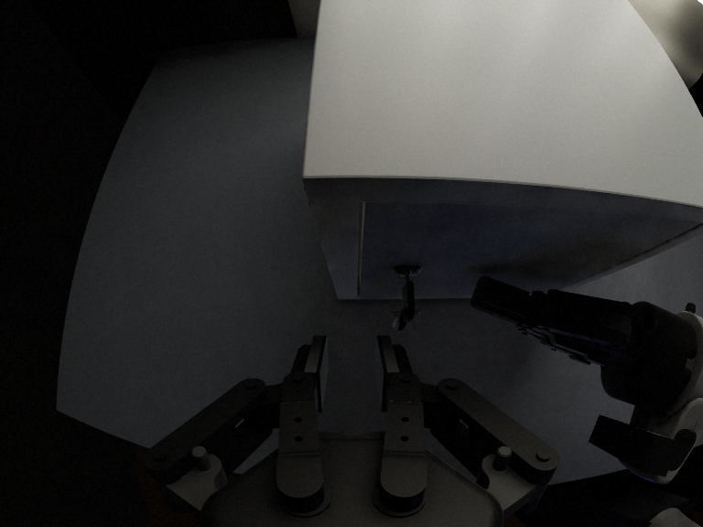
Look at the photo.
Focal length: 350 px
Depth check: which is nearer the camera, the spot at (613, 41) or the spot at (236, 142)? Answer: The spot at (613, 41)
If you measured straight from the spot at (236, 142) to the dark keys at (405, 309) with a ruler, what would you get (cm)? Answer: 31.8 centimeters
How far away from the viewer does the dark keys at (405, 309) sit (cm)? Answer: 22.6 centimeters
